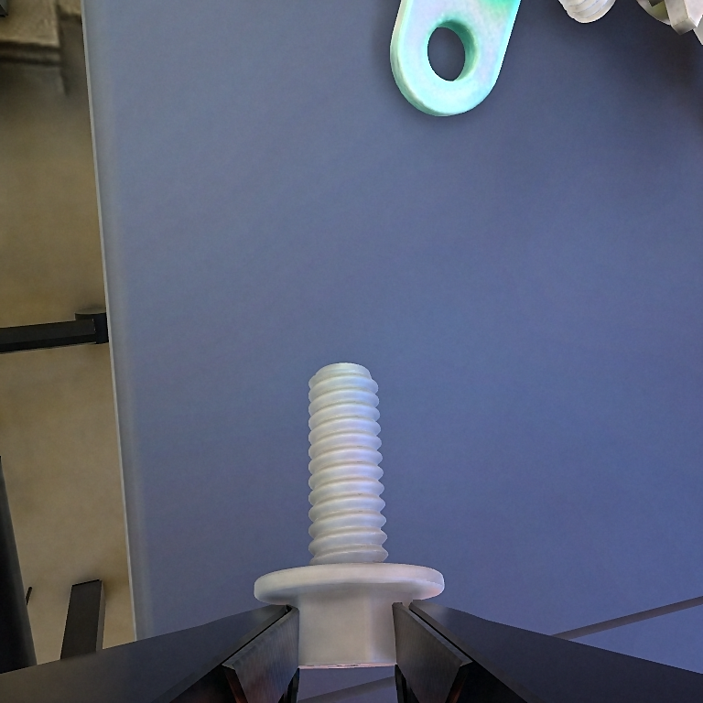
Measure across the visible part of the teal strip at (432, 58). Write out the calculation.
Real span: about 3.4 cm
Edges: (389, 58), (503, 58)
Span in pixels = 503 - 389 = 114 px
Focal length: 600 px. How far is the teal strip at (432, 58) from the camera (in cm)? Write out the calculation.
Distance from the camera = focal length * real span / span in pixels = 600 * 3.4 / 114 = 17.9 cm
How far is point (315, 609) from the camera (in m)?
0.10
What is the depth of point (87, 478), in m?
0.87
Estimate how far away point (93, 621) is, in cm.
82.4
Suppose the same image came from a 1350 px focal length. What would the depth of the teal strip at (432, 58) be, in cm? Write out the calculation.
Distance from the camera = focal length * real span / span in pixels = 1350 * 3.4 / 114 = 40.3 cm
